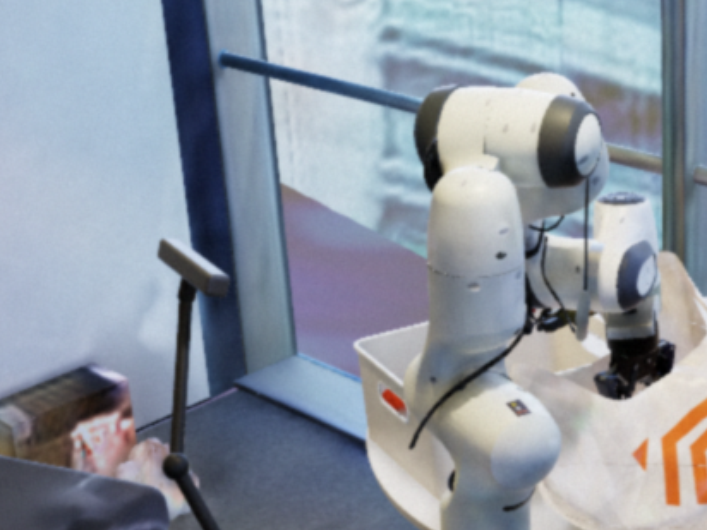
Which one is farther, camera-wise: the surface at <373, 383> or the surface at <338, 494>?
the surface at <338, 494>
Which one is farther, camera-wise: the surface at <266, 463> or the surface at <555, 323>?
the surface at <266, 463>
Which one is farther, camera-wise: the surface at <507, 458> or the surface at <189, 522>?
the surface at <189, 522>
